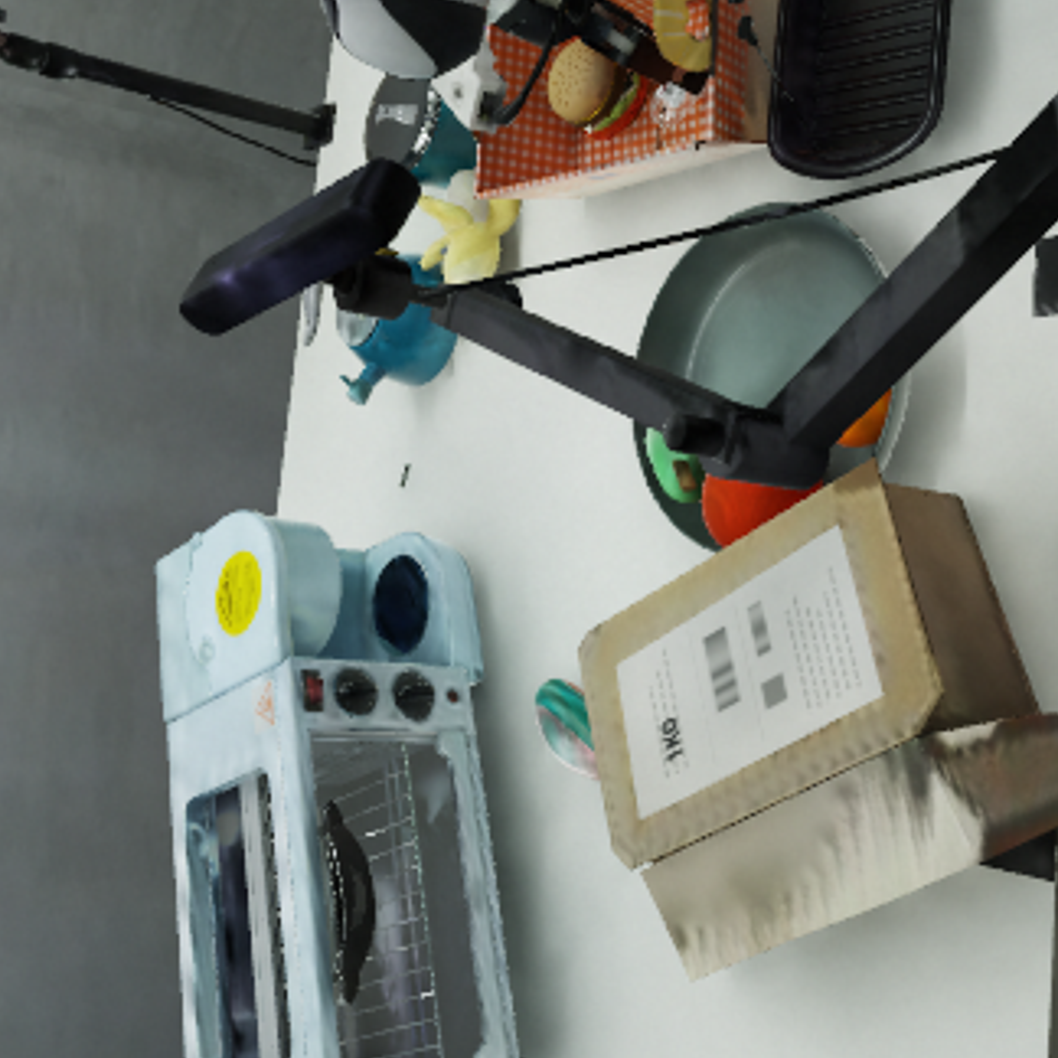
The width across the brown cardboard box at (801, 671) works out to 11 inches.
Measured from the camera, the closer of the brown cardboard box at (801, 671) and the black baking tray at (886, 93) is the brown cardboard box.
